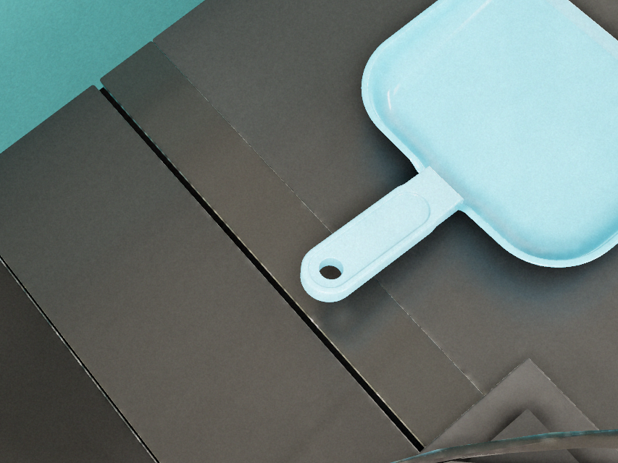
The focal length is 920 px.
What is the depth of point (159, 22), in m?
0.675
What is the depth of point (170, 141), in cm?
46.5
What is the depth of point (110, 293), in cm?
44.1
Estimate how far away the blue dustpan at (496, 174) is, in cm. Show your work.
True span ≈ 13.9 cm
Edge pixels: (386, 39), (571, 266)
Span in pixels = √((571 − 386)² + (266 − 39)²) = 293 px
Distance from the camera = focal length × true span / span in pixels = 920 × 13.9 / 293 = 43.6 cm
